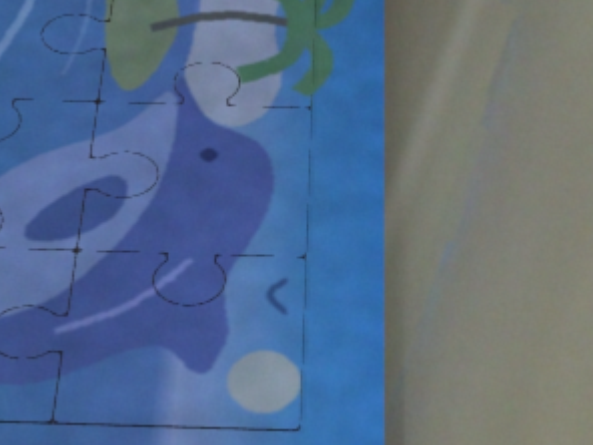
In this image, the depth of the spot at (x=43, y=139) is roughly 0.413 m.
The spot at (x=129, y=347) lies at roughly 0.374 m from the camera.
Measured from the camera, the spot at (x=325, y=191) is 0.404 m away.
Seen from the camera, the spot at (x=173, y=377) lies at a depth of 0.369 m.
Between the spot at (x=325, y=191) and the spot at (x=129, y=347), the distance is 0.051 m.
